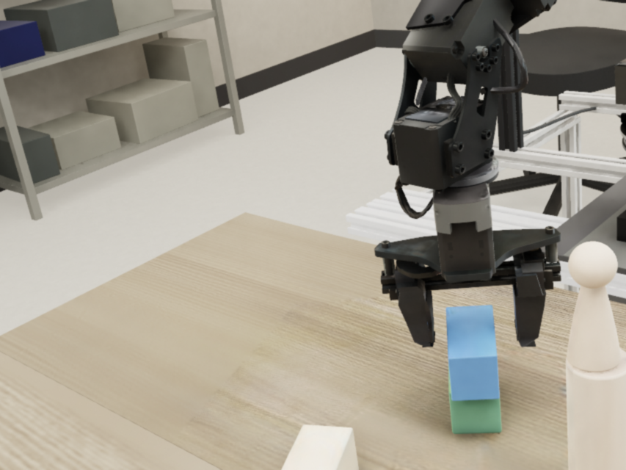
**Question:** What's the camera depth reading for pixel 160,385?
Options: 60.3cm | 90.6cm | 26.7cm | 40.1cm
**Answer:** 60.3cm

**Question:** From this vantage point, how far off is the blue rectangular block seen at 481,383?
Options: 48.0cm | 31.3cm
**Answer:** 48.0cm

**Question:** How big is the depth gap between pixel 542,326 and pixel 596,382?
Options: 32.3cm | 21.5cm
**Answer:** 21.5cm

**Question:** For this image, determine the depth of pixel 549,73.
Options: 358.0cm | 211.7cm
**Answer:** 211.7cm

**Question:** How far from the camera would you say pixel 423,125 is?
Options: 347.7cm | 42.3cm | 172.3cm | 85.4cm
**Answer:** 42.3cm

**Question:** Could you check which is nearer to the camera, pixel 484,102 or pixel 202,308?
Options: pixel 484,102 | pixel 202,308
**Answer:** pixel 484,102

